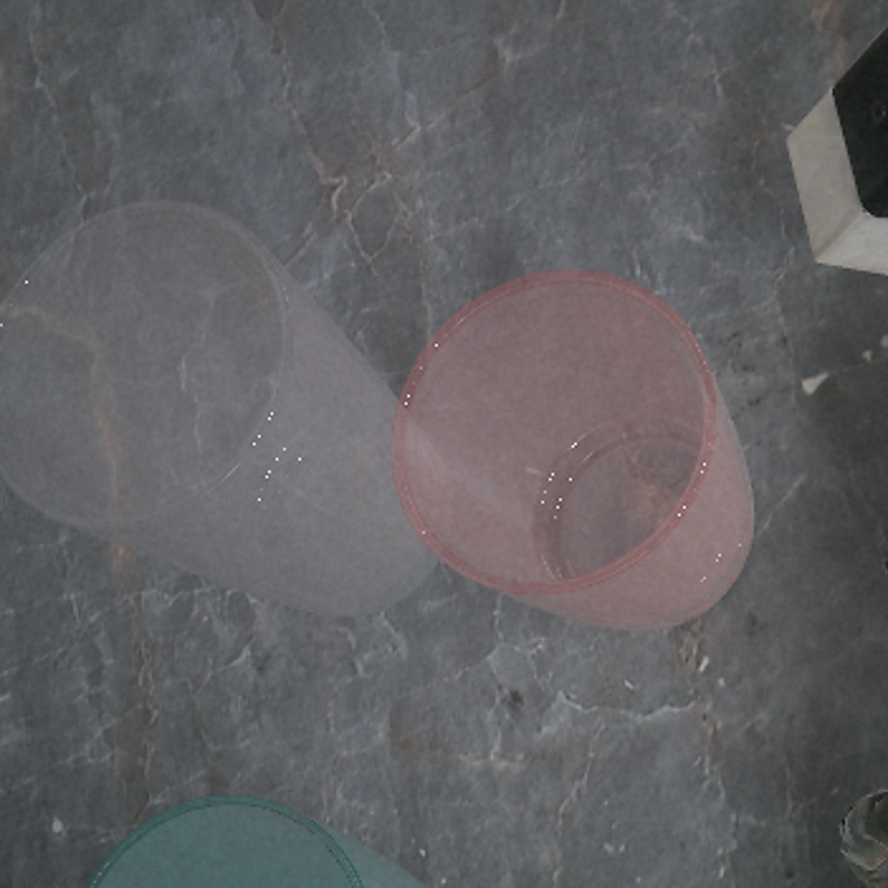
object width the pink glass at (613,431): 9.9 centimeters
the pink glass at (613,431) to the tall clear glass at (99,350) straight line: 14.6 centimeters
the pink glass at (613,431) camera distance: 63.0 centimeters
